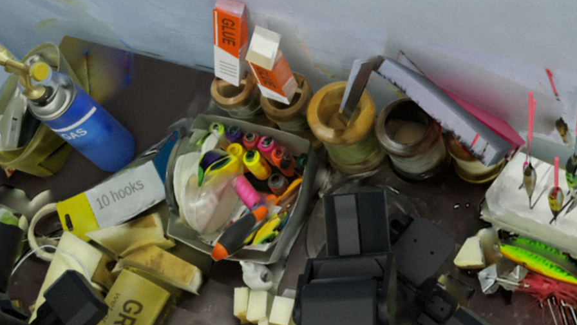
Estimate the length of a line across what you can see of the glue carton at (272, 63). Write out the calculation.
Real size ~ 4.3 cm
Opposite edges: (251, 71), (285, 60)
Size in pixels = sqrt((285 - 251)**2 + (71 - 60)**2) = 36 px
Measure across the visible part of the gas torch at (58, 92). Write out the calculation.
Real size ~ 6.5 cm
Opposite edges: (36, 117), (72, 79)
Size in pixels = sqrt((72 - 36)**2 + (117 - 79)**2) = 52 px
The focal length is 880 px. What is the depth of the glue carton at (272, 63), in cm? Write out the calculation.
Depth = focal length * real size / size in pixels = 880 * 4.3 / 36 = 105.1 cm
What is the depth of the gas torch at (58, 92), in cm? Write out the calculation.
Depth = focal length * real size / size in pixels = 880 * 6.5 / 52 = 110.0 cm
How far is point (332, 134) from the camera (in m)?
1.034
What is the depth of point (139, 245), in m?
1.107
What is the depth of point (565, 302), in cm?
98.2
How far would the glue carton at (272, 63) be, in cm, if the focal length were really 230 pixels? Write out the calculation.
Depth = focal length * real size / size in pixels = 230 * 4.3 / 36 = 27.5 cm
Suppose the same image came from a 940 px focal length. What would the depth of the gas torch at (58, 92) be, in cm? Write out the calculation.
Depth = focal length * real size / size in pixels = 940 * 6.5 / 52 = 117.5 cm
